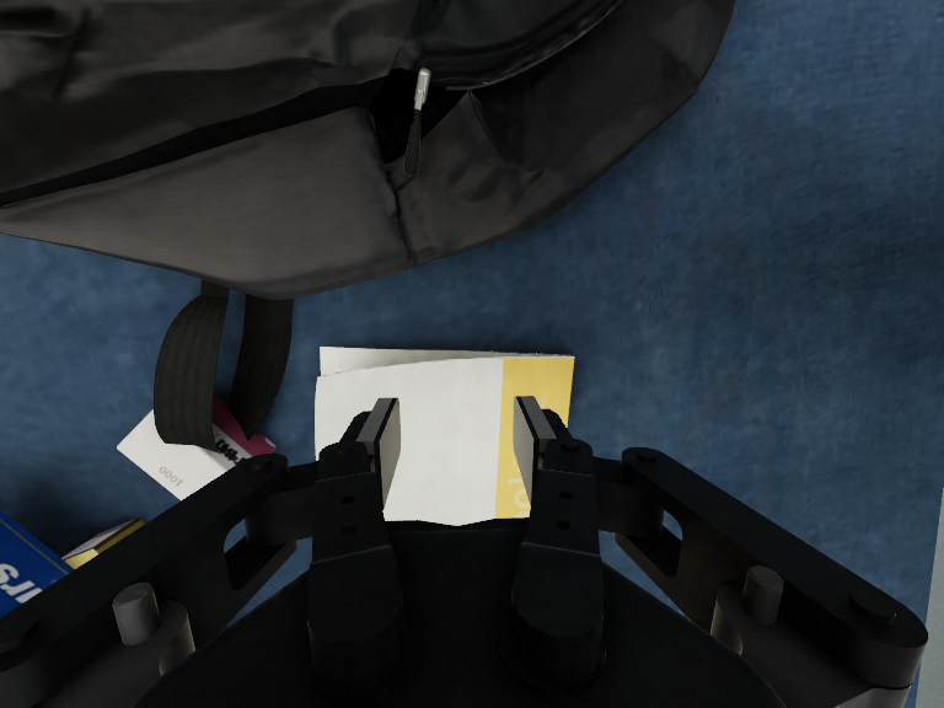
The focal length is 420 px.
| end effector to pixel <103, 508> axial | 103mm |
| gripper-frame offset to pixel <861, 341> | 253mm to the right, 3mm up and 110mm forward |
| pixel <402, 471> left-right relation to gripper | left |
| pixel <103, 508> offset left or right of the jaws | 225mm to the left |
